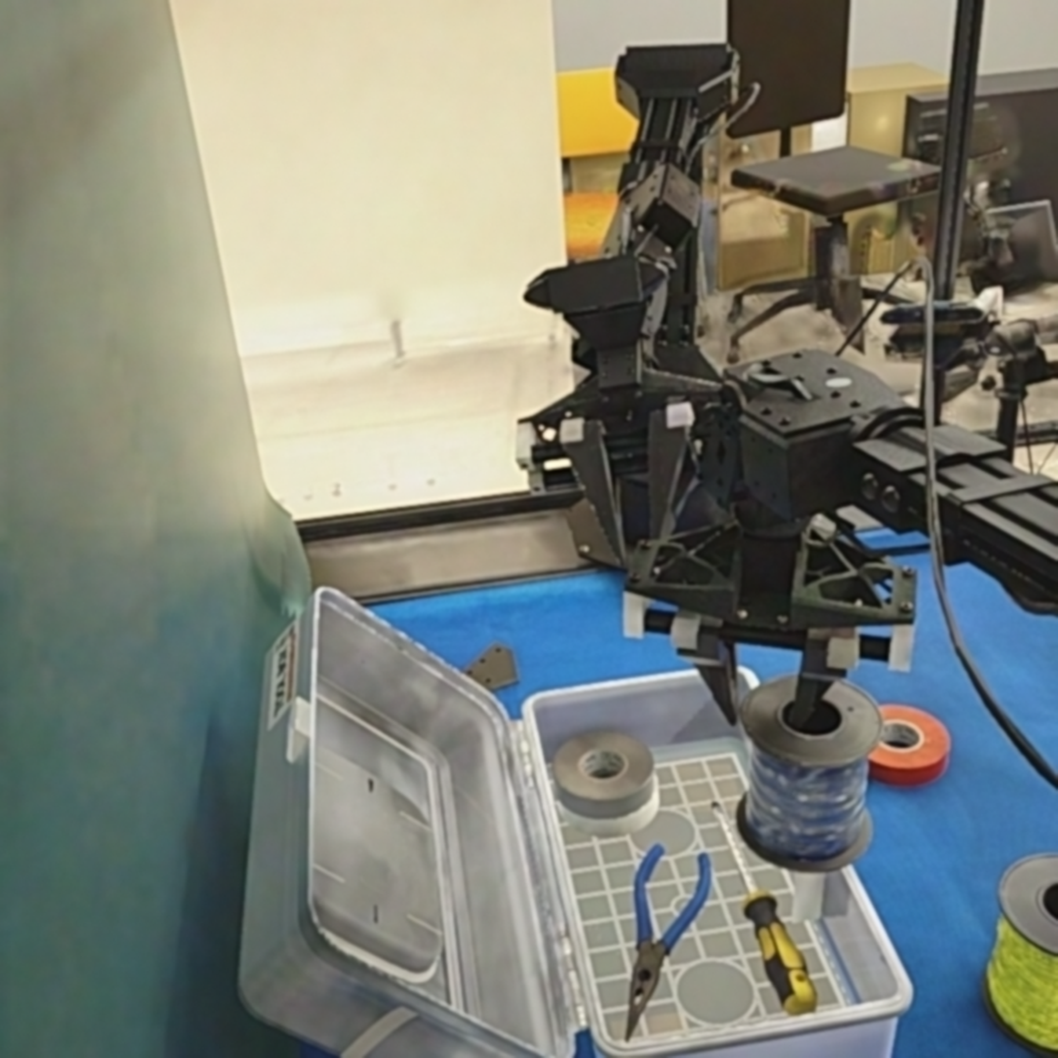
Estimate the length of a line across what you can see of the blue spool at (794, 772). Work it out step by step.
Physical span ≈ 6.6 cm
Edge pixels: (749, 771), (866, 776)
Apparent span = √((866 − 749)² + (776 − 771)²) = 117 px
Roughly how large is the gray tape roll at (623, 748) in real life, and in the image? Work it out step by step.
Physical span ≈ 7.3 cm
Edge pixels: (552, 775), (655, 775)
Apparent span = 655 − 552 = 103 px
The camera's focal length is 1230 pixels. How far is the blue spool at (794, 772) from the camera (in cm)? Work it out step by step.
Depth = focal length × physical span ÷ apparent span = 1230 × 6.6 ÷ 117 = 69.4 cm
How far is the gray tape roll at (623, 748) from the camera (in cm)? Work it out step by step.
Depth = focal length × physical span ÷ apparent span = 1230 × 7.3 ÷ 103 = 87.2 cm
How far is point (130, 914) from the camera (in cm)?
57.9
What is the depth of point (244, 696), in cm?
94.7
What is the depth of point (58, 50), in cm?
66.2
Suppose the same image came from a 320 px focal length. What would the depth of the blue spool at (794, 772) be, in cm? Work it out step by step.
Depth = focal length × physical span ÷ apparent span = 320 × 6.6 ÷ 117 = 18.1 cm
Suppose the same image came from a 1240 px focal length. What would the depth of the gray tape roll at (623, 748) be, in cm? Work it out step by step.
Depth = focal length × physical span ÷ apparent span = 1240 × 7.3 ÷ 103 = 87.9 cm
